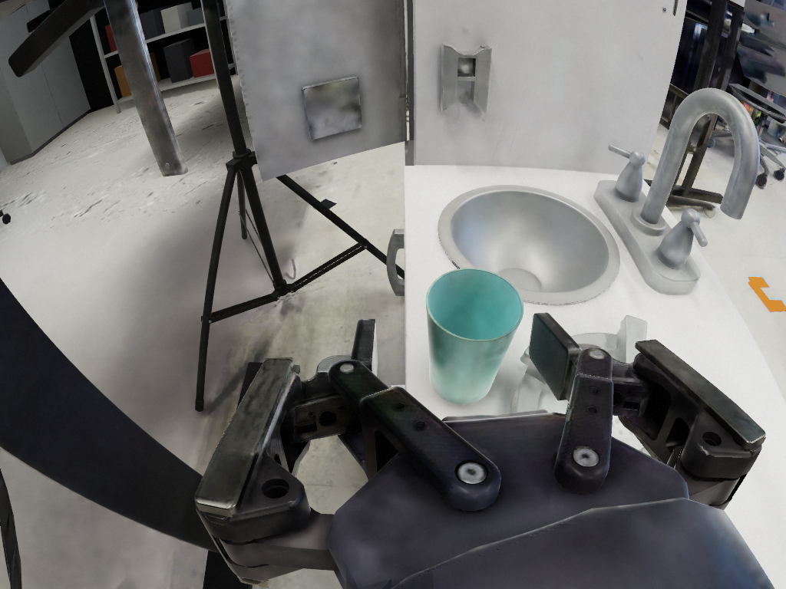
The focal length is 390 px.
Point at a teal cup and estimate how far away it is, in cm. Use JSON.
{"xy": [474, 333], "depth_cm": 22.8}
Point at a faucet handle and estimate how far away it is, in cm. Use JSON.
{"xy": [633, 182], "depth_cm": 32.4}
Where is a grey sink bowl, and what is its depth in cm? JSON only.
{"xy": [496, 227], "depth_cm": 38.9}
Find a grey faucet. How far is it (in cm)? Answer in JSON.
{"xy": [691, 106], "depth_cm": 21.3}
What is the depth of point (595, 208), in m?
0.36
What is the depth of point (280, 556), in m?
0.07
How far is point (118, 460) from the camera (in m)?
0.24
